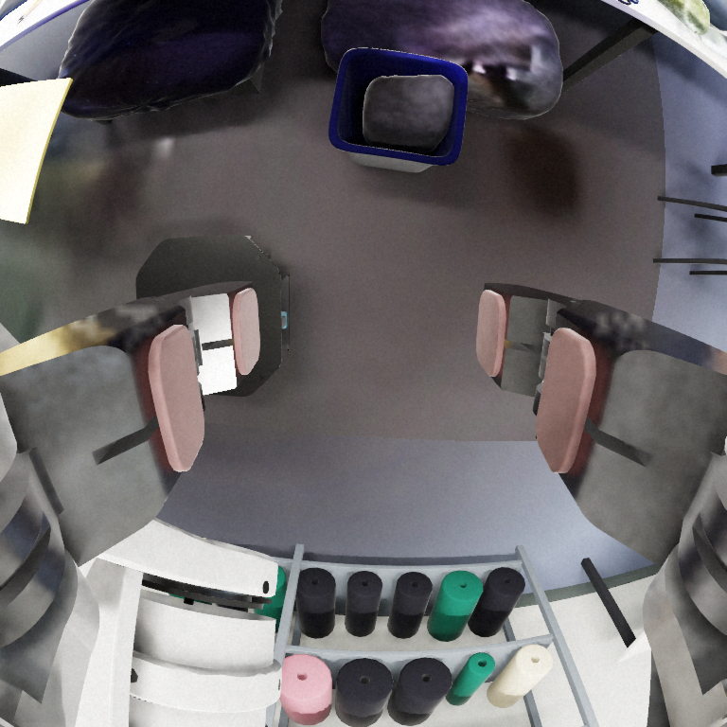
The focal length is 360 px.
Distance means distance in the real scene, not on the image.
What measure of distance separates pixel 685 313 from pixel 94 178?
2869 millimetres

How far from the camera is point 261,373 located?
3.664 ft

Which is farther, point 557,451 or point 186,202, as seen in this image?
point 186,202

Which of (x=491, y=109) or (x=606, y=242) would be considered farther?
(x=606, y=242)

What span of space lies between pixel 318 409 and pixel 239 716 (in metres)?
1.341

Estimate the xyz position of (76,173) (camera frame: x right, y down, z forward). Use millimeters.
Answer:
(-1310, -865, 1112)

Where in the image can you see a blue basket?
[356, 61]

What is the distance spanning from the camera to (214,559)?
14.5 centimetres

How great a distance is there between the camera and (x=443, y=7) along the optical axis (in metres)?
0.756

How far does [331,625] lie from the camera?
1545mm

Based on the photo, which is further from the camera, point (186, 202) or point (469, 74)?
point (186, 202)

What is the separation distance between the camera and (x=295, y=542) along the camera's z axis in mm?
1684

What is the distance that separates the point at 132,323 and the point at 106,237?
65.30 inches

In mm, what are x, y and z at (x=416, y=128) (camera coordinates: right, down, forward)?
(151, -676, 877)

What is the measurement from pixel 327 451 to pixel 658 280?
1.721 metres

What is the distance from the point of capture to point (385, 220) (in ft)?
3.995

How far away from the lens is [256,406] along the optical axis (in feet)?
4.736

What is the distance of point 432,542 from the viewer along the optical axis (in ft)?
5.510
